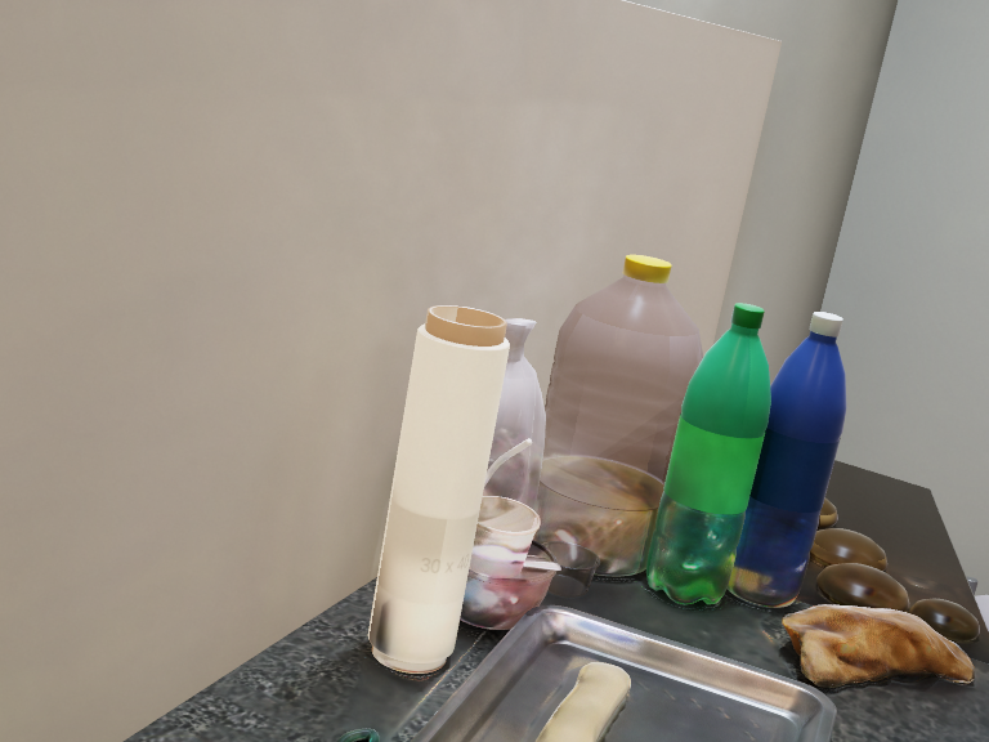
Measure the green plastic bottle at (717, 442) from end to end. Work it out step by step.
Physical span ≈ 29.7 cm
Edges: (679, 603), (745, 327)
Apparent span = √((745 − 679)² + (603 − 327)²) = 284 px
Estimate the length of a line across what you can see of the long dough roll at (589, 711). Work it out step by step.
Physical span ≈ 4.1 cm
Edges: (566, 697), (608, 723)
Apparent span = √((608 − 566)² + (723 − 697)²) = 49 px
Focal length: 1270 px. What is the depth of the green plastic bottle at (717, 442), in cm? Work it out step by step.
Distance from the camera = focal length × physical span ÷ apparent span = 1270 × 29.7 ÷ 284 = 132.8 cm
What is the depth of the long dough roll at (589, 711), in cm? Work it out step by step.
Distance from the camera = focal length × physical span ÷ apparent span = 1270 × 4.1 ÷ 49 = 106.3 cm
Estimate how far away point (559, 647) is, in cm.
120.1
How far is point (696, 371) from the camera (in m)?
1.309
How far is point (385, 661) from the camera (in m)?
1.113
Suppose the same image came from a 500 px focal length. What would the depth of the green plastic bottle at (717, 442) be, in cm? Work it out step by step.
Distance from the camera = focal length × physical span ÷ apparent span = 500 × 29.7 ÷ 284 = 52.3 cm
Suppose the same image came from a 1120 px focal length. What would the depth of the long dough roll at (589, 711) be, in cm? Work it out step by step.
Distance from the camera = focal length × physical span ÷ apparent span = 1120 × 4.1 ÷ 49 = 93.7 cm
